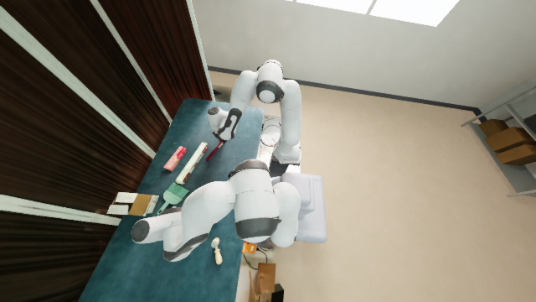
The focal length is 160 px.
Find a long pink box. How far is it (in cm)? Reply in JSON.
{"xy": [171, 165], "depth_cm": 107.7}
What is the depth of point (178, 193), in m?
1.017
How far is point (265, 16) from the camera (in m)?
2.041
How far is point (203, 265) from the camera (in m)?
0.857
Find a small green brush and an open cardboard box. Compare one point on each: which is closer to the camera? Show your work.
Small green brush: pixel (172, 190), depth ≈ 102.1 cm
Open cardboard box: pixel (123, 207), depth ≈ 80.9 cm
Compare the depths: 80.9 < 102.1
Answer: open cardboard box
